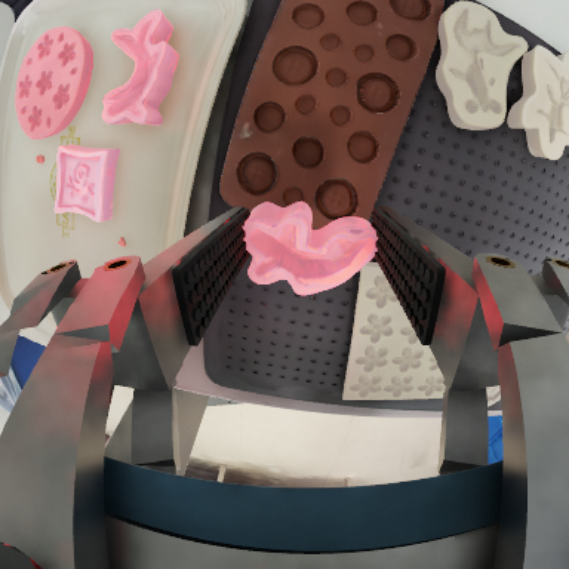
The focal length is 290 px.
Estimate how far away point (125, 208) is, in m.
0.200
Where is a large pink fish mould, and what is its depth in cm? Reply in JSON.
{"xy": [151, 79], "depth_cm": 13.9}
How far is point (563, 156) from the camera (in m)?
0.179
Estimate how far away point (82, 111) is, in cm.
16.0
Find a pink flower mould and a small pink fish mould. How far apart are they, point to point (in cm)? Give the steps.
Pink flower mould: at (61, 79), depth ≈ 13.3 cm
Small pink fish mould: at (298, 261), depth ≈ 13.3 cm
Gap across the image ≈ 25.8 cm
Depth gap = 13.3 − 13.3 = 0.0 cm
Straight-line distance = √(gap across the image² + depth gap²) = √(25.8² + 0.0²) = 25.8 cm
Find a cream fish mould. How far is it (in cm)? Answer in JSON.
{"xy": [482, 60], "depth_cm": 14.3}
